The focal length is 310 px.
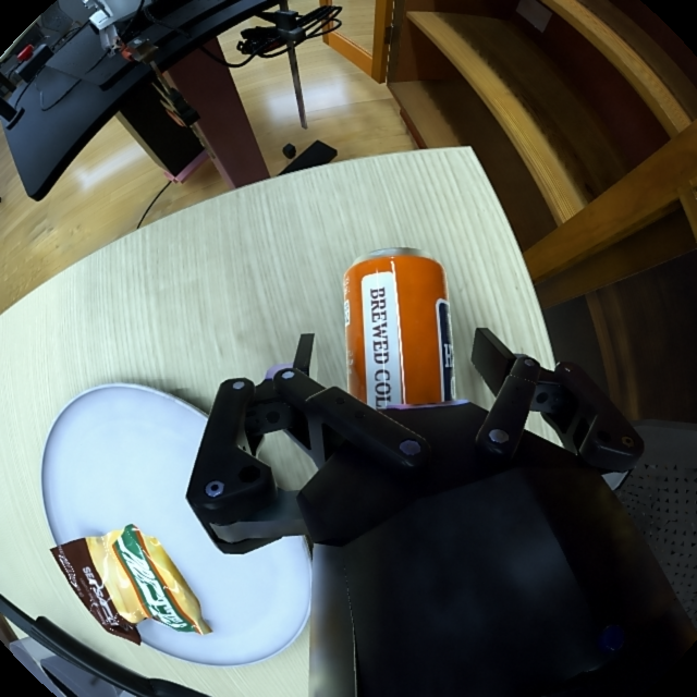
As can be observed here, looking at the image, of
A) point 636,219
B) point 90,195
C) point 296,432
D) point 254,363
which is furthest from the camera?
point 90,195

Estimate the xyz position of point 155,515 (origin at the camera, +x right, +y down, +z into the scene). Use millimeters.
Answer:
(-145, 125, 180)

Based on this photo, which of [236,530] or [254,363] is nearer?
[236,530]

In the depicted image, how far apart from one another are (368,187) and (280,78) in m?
1.411

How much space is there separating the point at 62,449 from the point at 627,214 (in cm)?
65.8

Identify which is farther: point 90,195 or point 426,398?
point 90,195

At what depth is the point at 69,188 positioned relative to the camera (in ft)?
3.250

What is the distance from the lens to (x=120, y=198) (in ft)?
3.186

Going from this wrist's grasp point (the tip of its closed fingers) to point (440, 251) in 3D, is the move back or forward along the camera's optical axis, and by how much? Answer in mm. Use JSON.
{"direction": "forward", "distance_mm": 30}

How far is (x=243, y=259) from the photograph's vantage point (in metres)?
0.202

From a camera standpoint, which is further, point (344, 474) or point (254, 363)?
point (254, 363)

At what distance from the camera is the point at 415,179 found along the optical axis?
0.208 metres

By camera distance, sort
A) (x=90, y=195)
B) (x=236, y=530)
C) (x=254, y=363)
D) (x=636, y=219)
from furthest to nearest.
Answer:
(x=90, y=195)
(x=636, y=219)
(x=254, y=363)
(x=236, y=530)

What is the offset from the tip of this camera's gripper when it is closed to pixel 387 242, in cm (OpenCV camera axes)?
(0.2, -6.6, 3.0)

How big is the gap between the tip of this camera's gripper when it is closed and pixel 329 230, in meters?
0.089

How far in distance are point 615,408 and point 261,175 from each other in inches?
32.42

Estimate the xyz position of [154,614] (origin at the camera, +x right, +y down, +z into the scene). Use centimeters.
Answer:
(-14.9, 20.5, 14.4)

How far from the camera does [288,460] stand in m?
0.190

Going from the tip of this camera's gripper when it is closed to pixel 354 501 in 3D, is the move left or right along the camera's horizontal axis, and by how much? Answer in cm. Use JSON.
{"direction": "left", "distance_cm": 2.3}

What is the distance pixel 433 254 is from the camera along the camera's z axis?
20.3 centimetres

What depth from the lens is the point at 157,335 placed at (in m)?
0.197

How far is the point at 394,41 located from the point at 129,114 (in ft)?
2.763

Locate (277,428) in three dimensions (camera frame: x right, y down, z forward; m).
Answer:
(-0.027, 0.031, 0.116)

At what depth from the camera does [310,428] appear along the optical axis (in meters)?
0.102

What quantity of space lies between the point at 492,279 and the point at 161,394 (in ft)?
0.777

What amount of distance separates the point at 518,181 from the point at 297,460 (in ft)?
3.489

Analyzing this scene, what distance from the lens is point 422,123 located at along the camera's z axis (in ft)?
2.763
